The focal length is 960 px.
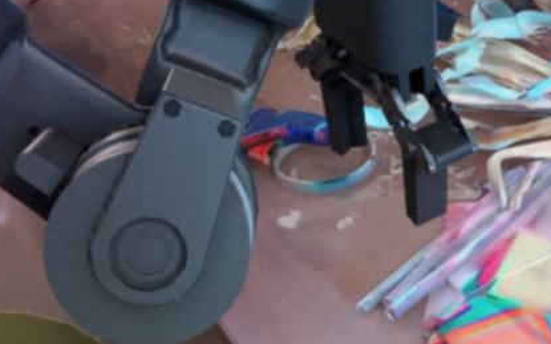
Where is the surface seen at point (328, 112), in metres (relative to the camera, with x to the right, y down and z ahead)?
(0.035, -0.039, 0.633)

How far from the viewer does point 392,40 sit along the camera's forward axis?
508 millimetres

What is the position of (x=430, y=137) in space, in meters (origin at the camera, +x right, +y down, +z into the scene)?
(0.087, -0.019, 0.534)

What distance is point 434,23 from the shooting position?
0.52 m

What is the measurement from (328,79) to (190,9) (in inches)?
8.34

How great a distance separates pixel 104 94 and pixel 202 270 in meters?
0.09

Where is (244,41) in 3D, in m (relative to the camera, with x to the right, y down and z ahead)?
(-0.013, -0.057, 0.422)

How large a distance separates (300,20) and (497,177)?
1.229 ft

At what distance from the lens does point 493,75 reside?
881 mm

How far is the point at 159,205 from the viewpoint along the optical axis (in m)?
0.31

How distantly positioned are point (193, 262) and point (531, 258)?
445 mm

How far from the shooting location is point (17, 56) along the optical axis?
35.9 cm

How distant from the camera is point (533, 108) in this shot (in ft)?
2.72

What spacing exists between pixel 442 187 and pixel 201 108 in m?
0.29

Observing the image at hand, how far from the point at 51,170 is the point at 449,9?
0.32 m

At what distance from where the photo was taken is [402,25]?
1.648 ft

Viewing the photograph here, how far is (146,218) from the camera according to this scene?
31.0 cm

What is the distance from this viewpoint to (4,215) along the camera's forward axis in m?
2.11
